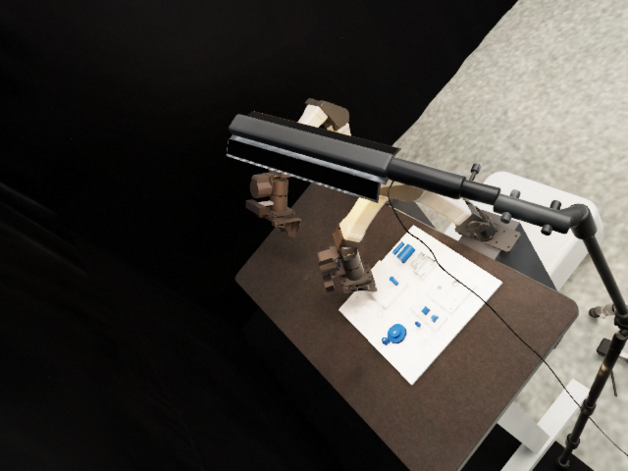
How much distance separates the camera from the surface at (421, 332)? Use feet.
Around 4.7 feet.
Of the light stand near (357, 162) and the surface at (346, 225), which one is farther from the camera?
The surface at (346, 225).
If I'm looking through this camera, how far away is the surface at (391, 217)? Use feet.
Around 5.7 feet.
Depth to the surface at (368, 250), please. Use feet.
Around 5.7 feet.
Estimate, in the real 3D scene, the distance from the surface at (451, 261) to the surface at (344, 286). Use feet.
Around 1.1 feet.
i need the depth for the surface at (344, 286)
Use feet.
Around 4.9 feet.
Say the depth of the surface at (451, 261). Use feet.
Around 4.9 feet.
